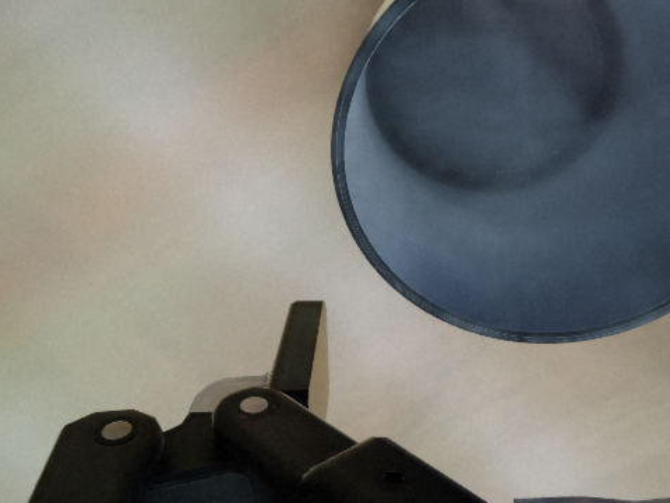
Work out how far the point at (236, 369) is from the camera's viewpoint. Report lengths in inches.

9.7 in

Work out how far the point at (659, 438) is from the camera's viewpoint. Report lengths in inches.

9.7 in

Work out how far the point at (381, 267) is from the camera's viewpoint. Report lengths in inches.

5.2 in

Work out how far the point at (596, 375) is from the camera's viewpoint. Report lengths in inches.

9.4 in

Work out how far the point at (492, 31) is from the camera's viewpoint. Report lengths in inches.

7.9 in

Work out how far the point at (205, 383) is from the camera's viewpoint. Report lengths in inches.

9.8 in

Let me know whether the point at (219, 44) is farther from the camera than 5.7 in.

Yes

